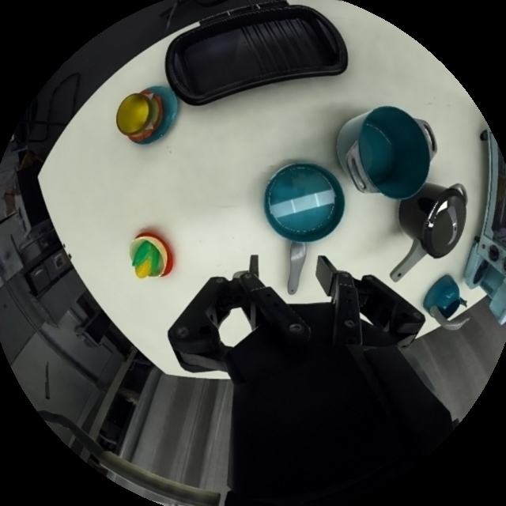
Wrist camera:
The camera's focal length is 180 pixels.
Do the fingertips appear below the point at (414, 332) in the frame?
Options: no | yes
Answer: no
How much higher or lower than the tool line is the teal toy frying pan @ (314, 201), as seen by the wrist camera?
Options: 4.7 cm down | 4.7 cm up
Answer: 4.7 cm up
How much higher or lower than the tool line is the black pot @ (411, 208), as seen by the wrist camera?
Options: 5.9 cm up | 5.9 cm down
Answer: 5.9 cm up
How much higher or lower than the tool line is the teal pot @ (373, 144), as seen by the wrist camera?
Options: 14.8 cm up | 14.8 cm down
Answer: 14.8 cm up
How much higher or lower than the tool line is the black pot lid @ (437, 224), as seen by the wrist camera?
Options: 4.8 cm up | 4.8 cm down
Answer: 4.8 cm up
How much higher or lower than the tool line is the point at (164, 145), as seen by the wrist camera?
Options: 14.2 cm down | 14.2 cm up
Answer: 14.2 cm up
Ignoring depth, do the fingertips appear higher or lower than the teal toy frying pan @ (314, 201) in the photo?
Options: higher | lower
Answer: lower
